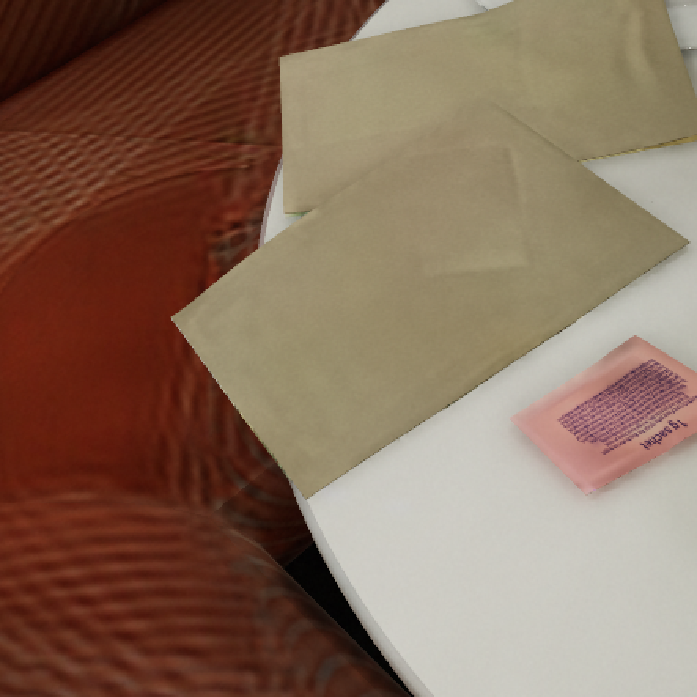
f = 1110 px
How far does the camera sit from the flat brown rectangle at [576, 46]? approximately 473 mm
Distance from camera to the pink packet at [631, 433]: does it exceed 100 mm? yes
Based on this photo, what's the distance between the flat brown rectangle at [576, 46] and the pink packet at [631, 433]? approximately 202 mm
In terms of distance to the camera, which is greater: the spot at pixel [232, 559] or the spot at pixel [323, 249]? the spot at pixel [232, 559]
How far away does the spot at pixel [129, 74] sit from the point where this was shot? approximately 1013 mm
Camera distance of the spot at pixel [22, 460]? approximately 726 mm
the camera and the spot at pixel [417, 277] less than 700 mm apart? yes
